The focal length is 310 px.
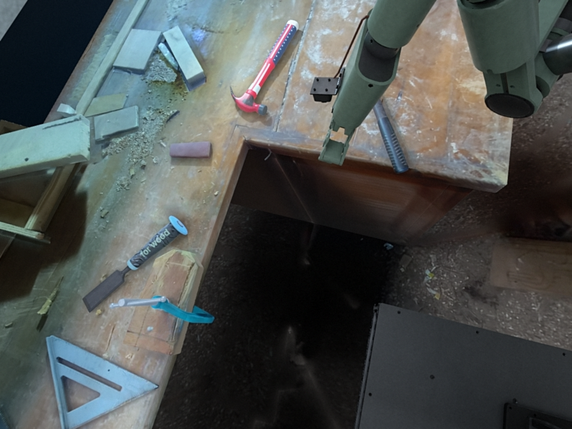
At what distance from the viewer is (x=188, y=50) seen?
826 mm

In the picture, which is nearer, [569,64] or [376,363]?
[569,64]

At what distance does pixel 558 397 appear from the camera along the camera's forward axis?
2.823ft

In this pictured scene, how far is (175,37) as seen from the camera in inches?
33.33

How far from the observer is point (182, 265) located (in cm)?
62.6

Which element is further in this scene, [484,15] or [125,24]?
[125,24]

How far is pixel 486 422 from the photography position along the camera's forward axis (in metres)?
0.863

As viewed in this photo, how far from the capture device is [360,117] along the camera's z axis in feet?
1.229

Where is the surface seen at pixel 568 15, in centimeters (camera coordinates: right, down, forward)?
(35.4, -24.8, 39.2)

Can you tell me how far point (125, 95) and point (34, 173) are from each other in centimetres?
28.8

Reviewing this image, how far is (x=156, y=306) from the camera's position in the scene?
57.1cm

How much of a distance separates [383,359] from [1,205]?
106.5cm

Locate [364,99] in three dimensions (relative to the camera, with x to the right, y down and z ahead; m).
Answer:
(0.085, -0.125, 0.341)

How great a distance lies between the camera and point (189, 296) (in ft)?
1.999

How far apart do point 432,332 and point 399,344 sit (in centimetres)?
10.8

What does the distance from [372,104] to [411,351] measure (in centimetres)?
84.3

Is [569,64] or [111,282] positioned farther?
[111,282]

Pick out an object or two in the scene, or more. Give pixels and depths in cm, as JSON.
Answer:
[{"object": "grey speed square", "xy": [117, 398], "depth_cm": 59.1}, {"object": "pale rectangular block", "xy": [191, 61], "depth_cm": 81.3}, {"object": "pale board", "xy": [26, 145], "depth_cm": 67.6}, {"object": "grey board", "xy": [120, 125], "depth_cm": 79.1}, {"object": "pale grey slab", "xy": [143, 51], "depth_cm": 85.5}, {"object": "wood chisel", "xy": [89, 300], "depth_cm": 66.0}]
